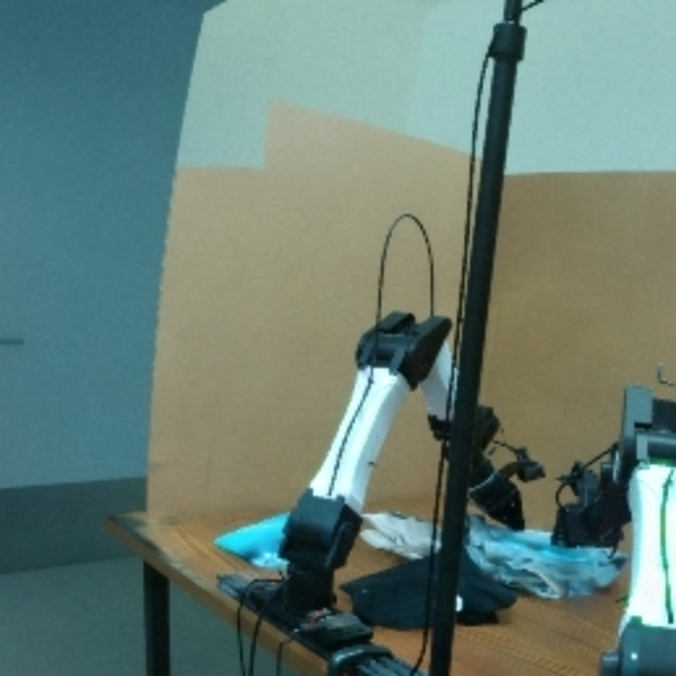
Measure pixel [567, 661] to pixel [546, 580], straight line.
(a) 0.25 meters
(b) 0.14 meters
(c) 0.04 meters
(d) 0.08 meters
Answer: (a) 0.25 meters
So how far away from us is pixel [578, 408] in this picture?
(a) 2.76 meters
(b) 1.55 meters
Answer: (b) 1.55 meters
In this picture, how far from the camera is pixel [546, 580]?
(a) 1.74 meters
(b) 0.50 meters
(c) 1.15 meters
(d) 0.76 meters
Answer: (c) 1.15 meters
